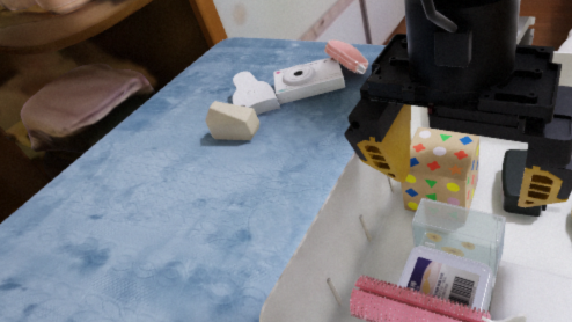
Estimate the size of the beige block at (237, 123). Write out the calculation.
Actual size ≈ 6.4 cm
Edges: (206, 118), (259, 128)
Apparent size = √((259 - 206)² + (128 - 118)²) = 54 px
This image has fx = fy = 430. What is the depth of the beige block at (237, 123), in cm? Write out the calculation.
Distance from the camera = focal length × actual size / apparent size = 430 × 6.4 / 54 = 51.0 cm
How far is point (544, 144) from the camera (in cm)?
20.9
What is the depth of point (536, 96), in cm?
20.6
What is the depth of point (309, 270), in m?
0.291
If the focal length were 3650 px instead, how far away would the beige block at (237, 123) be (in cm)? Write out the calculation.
Distance from the camera = focal length × actual size / apparent size = 3650 × 6.4 / 54 = 432.6 cm
